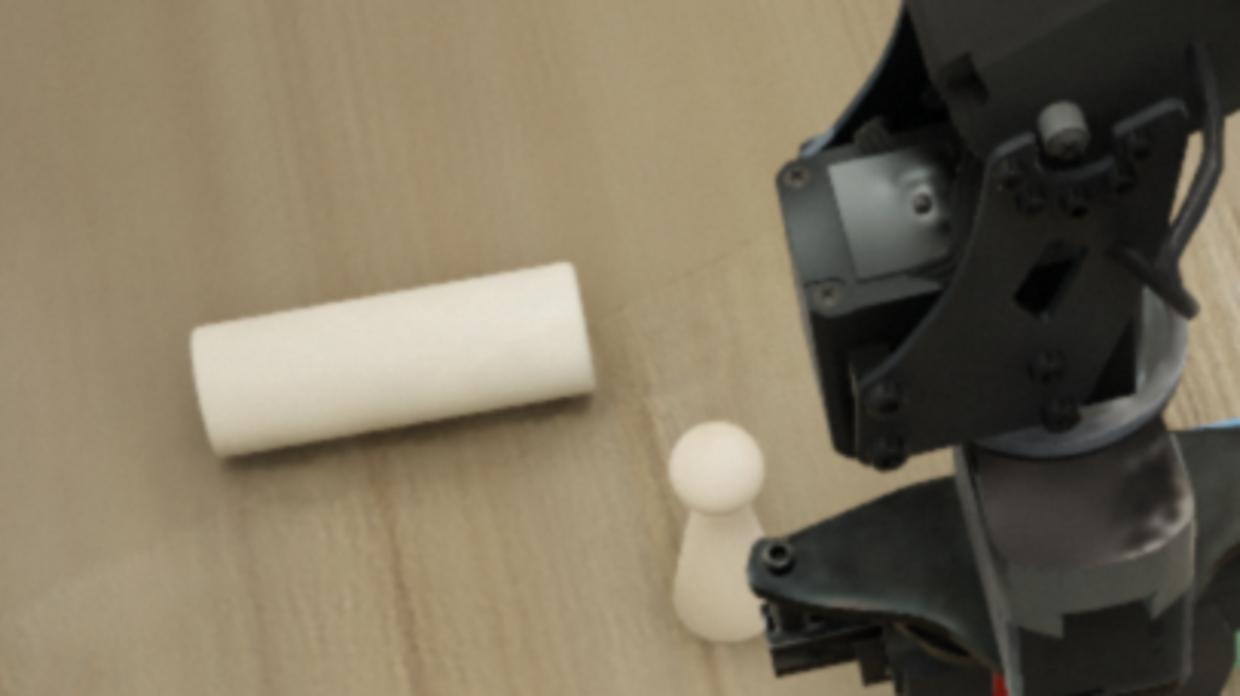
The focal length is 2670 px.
distance from camera to the natural wood cylinder @ (x=426, y=349)? Tell me briefly. 61.2 cm.
the natural wood cylinder @ (x=426, y=349), width
Tell me briefly. 3.0 cm wide.
How long is the natural wood cylinder @ (x=426, y=349) in actual size? Tell me briefly. Approximately 9.0 cm.
